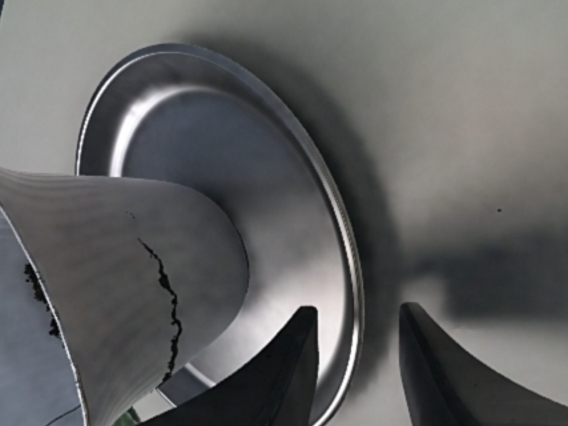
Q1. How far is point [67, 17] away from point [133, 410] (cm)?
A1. 27.7

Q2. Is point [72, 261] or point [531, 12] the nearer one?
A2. point [531, 12]

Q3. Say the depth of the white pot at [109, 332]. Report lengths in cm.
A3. 11.6

